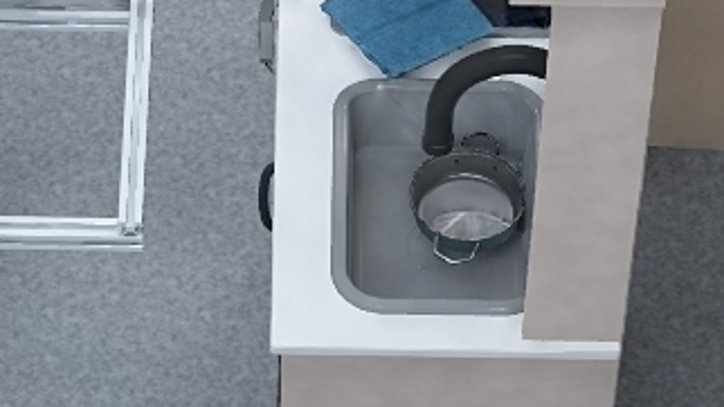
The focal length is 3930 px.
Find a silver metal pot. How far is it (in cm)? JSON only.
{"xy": [489, 187], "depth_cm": 334.9}
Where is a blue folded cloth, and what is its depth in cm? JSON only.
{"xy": [417, 5], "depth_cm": 338.2}
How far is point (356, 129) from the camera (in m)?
3.347
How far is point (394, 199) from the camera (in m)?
3.339
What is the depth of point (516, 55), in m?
3.113
